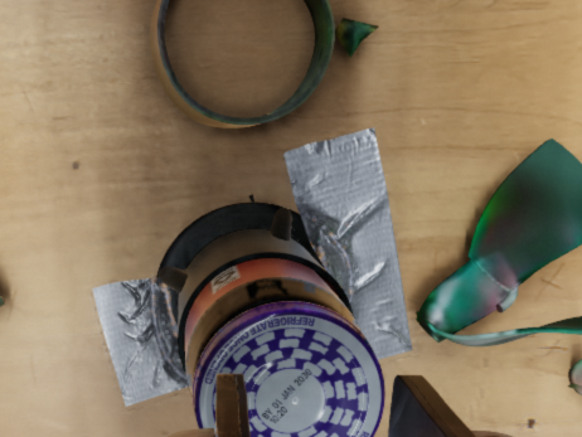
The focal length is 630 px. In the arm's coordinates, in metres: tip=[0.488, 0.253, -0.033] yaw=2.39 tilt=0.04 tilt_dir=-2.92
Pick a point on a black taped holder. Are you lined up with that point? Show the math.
Black taped holder: pixel (353, 266)
Going straight down, the gripper lands at: (288, 352)
Error right in the picture: about 0.056 m
Error up in the picture: about 0.003 m
Picture right, in the arm's axes = (cos(yaw), sin(yaw)) = (cos(2.39), sin(2.39)) = (-0.731, 0.683)
Picture up, in the arm's axes = (-sin(yaw), cos(yaw)) = (-0.683, -0.731)
Move = error right * picture right + error up * picture up = 0.056 * (-0.731, 0.683) + 0.003 * (-0.683, -0.731) = (-0.043, 0.036) m
New position = tip + move = (0.488, 0.253) + (-0.043, 0.036) = (0.445, 0.289) m
Length of the move = sqrt((-0.043)^2 + 0.036^2) = 0.056 m
Lined up (within 0.02 m)? 0.056 >= 0.02, so no
